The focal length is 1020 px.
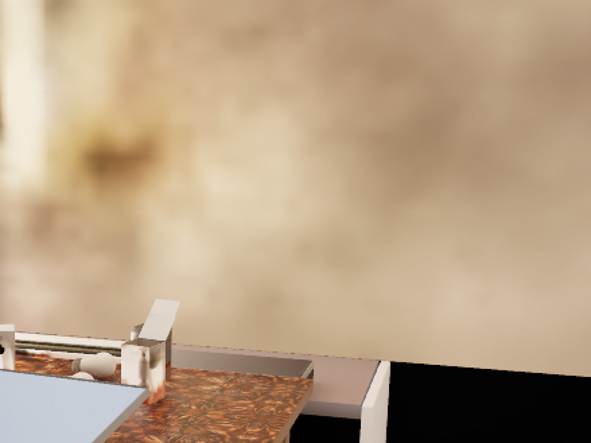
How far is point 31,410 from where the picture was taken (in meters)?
1.140

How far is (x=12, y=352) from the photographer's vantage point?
1.429m

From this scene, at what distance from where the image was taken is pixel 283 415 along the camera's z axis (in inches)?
57.37

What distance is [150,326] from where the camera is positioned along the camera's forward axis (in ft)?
5.061

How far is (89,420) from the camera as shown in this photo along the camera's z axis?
1.119 meters

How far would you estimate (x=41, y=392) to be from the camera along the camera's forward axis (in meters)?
1.200

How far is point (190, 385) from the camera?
159.9cm

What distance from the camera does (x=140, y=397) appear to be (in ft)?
3.973

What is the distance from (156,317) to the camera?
155.3 cm
